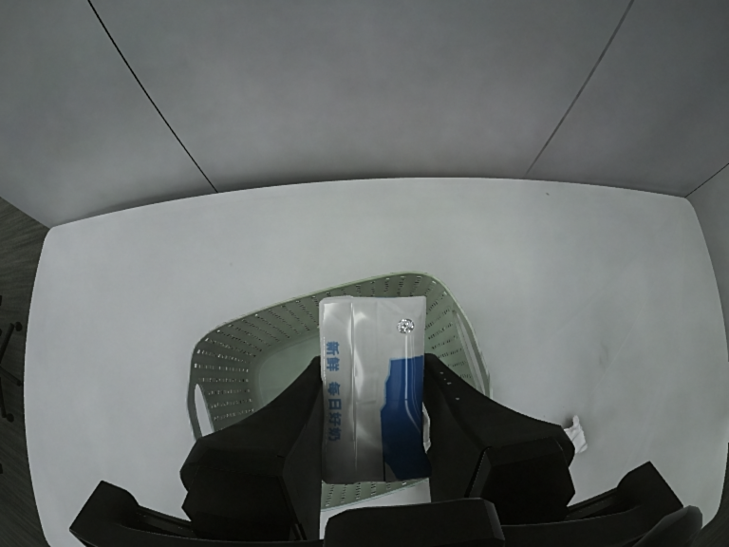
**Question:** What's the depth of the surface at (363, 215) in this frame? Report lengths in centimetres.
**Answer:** 34.3 cm

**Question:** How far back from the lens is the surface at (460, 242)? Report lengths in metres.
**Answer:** 0.330 m

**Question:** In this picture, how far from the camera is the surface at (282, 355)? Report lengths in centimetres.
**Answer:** 29.5 cm

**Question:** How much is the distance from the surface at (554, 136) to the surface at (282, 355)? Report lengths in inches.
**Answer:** 14.4 in

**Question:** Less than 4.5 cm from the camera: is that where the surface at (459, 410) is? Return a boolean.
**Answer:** false

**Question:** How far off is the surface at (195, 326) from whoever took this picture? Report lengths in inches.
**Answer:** 12.2 in

